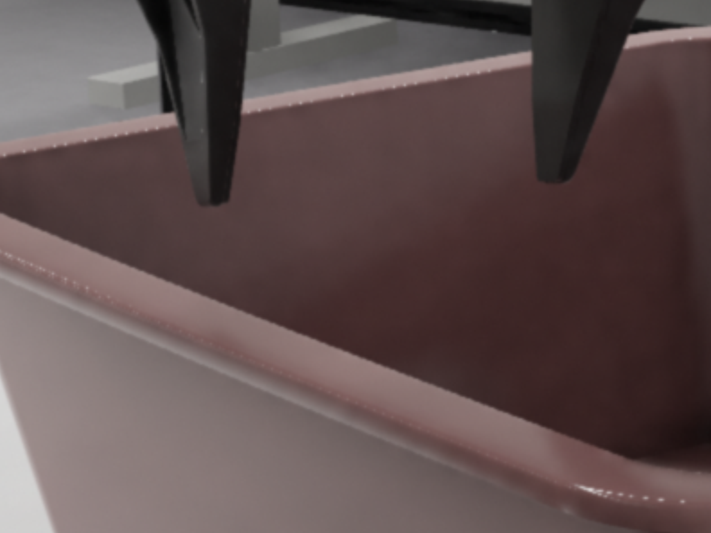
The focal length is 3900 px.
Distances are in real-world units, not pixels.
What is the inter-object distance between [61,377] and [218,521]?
0.184ft

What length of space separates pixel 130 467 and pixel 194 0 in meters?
0.12

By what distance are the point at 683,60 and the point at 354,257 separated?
0.302 ft

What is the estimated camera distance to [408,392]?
590mm

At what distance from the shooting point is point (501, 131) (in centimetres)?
83.0

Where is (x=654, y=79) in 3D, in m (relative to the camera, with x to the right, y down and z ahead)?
(0.065, -0.041, 0.848)

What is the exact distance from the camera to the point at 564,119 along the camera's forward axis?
0.67 m

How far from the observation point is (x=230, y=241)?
798mm

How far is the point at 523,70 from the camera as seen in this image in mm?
833

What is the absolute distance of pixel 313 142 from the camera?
0.81 meters

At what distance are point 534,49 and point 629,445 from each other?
17.9cm

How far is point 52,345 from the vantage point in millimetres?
724

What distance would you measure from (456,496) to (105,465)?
141 mm

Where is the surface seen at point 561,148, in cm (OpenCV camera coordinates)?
(3.5, -2.0, 67.1)

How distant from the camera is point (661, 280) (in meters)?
0.85

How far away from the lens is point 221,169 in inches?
25.68

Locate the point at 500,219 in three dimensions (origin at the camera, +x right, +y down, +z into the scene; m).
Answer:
(0.031, -0.010, 0.829)
